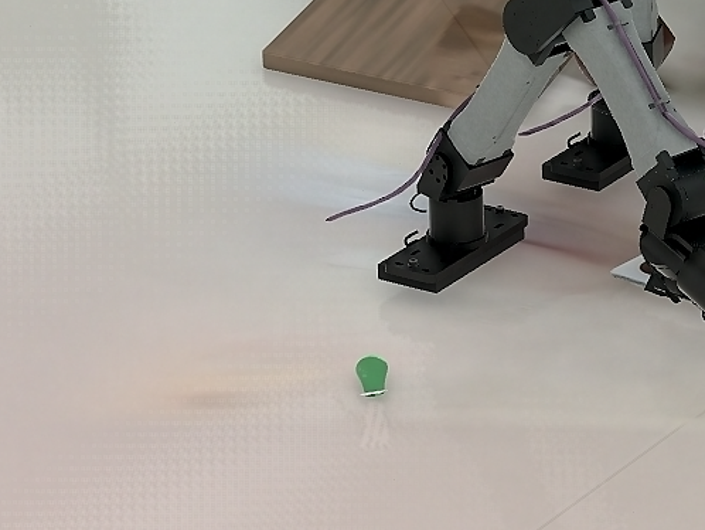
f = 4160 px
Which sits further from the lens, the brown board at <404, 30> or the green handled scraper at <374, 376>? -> The brown board
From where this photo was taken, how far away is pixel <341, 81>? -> 529 cm
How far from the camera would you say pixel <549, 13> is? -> 439 cm
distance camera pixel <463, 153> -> 461 cm
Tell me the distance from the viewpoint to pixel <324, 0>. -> 551 cm
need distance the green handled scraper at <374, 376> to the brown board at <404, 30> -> 104 cm
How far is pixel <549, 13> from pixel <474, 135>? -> 24 cm
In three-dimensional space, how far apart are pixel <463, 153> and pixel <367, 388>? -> 33 cm
